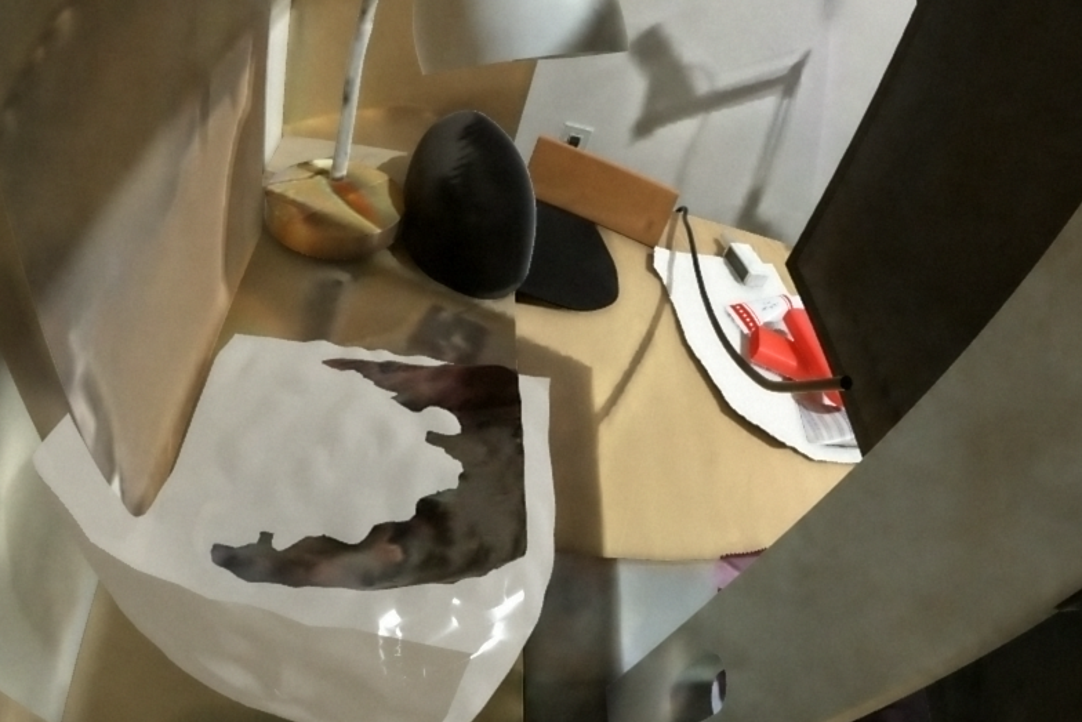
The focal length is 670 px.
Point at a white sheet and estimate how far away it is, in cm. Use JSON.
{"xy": [318, 489], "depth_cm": 35.6}
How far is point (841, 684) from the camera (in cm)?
17.3
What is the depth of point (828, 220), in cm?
34.3
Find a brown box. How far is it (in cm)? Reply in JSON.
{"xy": [606, 200], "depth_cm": 66.0}
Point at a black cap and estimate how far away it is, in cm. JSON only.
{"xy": [447, 182], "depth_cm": 51.4}
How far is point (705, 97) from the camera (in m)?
1.339
